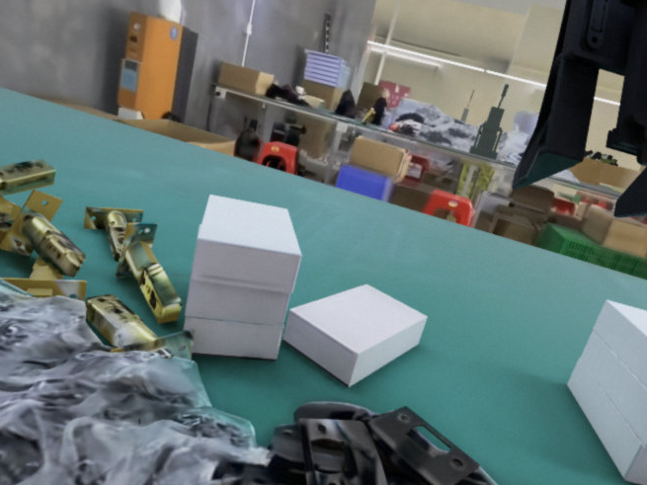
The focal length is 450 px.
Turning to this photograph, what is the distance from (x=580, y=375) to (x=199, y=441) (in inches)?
13.20

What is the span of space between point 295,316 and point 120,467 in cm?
18.1

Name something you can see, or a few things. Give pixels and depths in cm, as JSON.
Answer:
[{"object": "plastic bag", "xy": [73, 360], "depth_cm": 24.0}, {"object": "brass latch", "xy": [104, 319], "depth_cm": 32.1}]

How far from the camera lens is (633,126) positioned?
209 mm

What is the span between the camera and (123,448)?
0.202 metres

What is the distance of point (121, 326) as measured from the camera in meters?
0.310

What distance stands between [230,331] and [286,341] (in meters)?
0.058

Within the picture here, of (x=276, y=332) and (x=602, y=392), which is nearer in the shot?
(x=276, y=332)

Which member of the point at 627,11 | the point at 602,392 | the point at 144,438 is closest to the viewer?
the point at 144,438

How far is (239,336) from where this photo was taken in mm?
331

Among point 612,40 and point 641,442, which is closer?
point 612,40

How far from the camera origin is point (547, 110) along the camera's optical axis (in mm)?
268

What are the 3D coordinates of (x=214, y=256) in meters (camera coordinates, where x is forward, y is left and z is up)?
(0.302, 0.072, -0.009)

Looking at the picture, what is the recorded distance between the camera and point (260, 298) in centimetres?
32.5

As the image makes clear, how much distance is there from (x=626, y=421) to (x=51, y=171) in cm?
49.7

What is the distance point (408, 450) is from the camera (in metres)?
0.262

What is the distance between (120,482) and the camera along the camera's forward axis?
0.626 feet

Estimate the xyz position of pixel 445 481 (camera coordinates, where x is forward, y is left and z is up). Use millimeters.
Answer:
(246, -66, -128)
